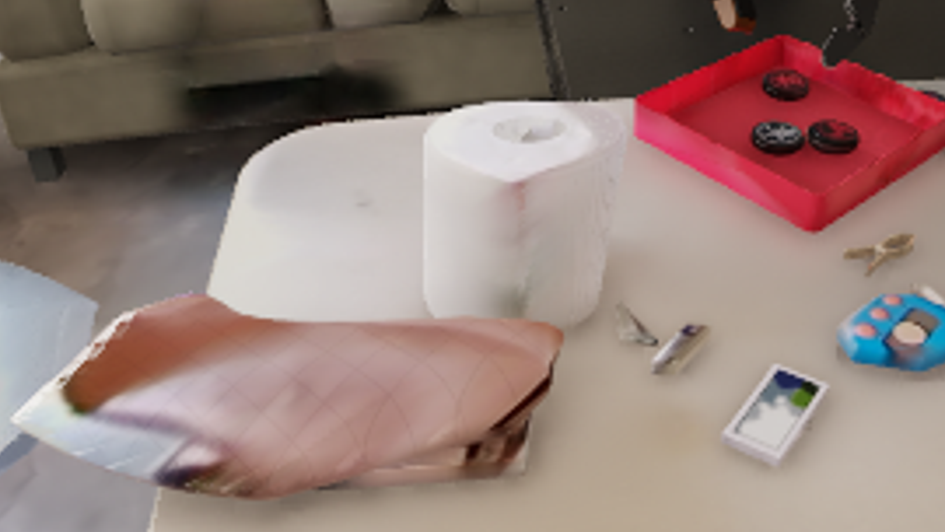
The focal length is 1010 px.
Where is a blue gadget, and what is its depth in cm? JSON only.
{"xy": [915, 323], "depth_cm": 60.4}
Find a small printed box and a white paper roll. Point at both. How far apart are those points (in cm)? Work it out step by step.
Small printed box: at (775, 400), depth ≈ 56.7 cm
White paper roll: at (530, 218), depth ≈ 57.2 cm
Gap across the image ≈ 17.6 cm
Depth gap = 57.2 − 56.7 = 0.5 cm
Distance = √(gap across the image² + depth gap²) = √(17.6² + 0.5²) = 17.6 cm
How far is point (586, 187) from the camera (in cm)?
57.4
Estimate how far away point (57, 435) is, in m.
0.519
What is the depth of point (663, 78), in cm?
104.7
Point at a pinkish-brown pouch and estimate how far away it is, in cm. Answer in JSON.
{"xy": [435, 383], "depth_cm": 51.8}
